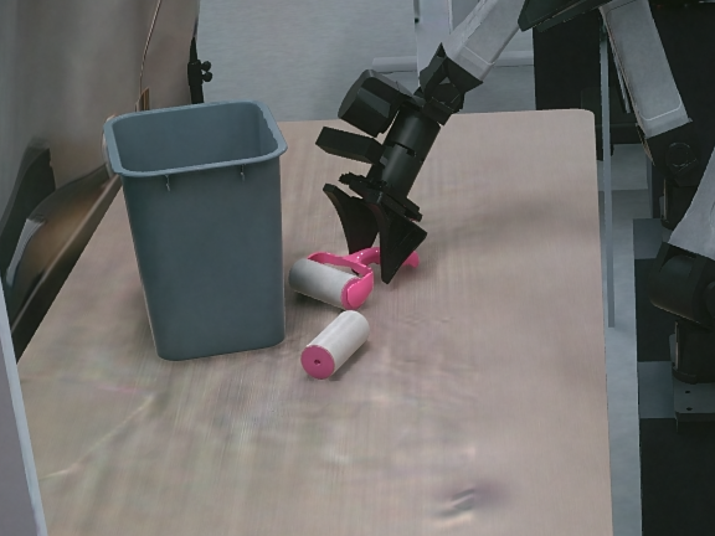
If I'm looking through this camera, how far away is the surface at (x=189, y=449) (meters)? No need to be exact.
2.1
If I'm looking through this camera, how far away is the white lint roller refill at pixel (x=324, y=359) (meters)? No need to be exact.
2.2
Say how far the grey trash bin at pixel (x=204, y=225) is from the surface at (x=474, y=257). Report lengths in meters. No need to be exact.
0.4
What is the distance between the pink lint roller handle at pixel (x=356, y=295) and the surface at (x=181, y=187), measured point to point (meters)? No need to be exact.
0.3
